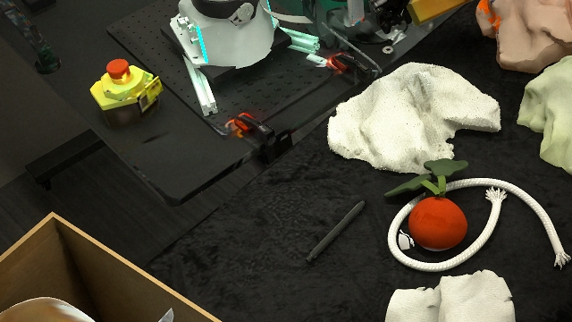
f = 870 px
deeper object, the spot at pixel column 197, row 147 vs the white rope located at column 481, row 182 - the spot at pixel column 197, row 147
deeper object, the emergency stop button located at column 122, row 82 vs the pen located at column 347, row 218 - the emergency stop button
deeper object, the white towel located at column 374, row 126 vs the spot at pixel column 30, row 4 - the spot at pixel column 30, row 4
